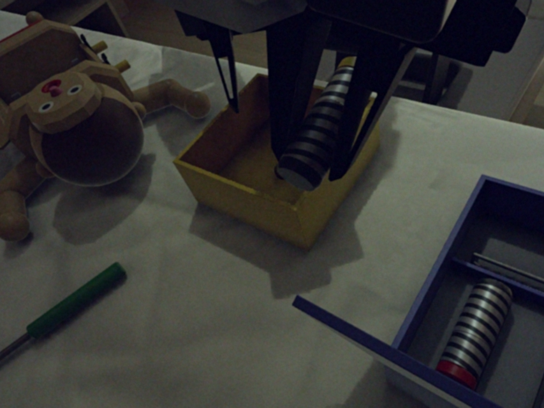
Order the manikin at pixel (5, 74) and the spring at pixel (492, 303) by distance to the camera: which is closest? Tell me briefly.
The spring, it seems.
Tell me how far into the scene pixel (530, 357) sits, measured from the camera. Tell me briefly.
25 cm from the camera.
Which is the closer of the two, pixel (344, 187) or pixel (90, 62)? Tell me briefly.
Pixel (344, 187) is closer.
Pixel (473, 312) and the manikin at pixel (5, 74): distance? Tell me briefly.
They're about 58 cm apart.
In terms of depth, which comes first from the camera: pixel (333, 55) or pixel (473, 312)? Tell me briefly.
Should be pixel (473, 312).
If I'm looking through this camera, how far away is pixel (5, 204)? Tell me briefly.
About 43 cm from the camera.
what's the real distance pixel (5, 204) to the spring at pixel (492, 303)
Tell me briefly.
My estimate is 44 cm.
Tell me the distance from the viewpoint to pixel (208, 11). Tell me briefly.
Looks like 8 cm.
